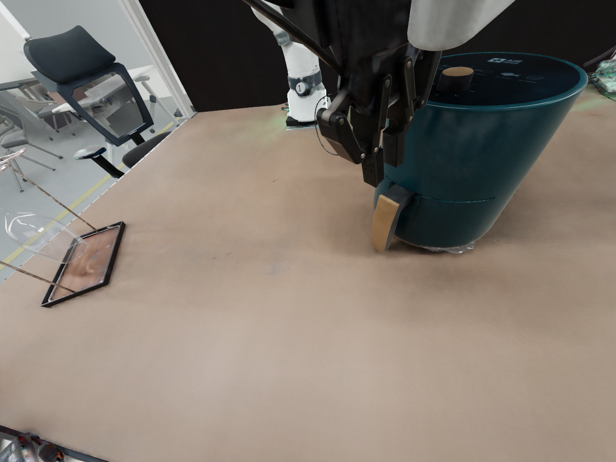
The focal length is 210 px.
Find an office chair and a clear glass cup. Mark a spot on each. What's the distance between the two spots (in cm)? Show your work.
Office chair: at (131, 158), depth ≈ 158.1 cm
Clear glass cup: at (56, 241), depth ≈ 43.3 cm
Difference in the image plane ≈ 96.8 cm
Depth difference = 158.1 − 43.3 = 114.8 cm
Distance = √(difference in the image plane² + depth difference²) = √(96.8² + 114.8²) = 150.2 cm
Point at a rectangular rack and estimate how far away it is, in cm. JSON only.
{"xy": [91, 277], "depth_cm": 49.6}
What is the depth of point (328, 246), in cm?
45.8
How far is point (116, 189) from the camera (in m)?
0.748
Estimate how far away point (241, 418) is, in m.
0.294
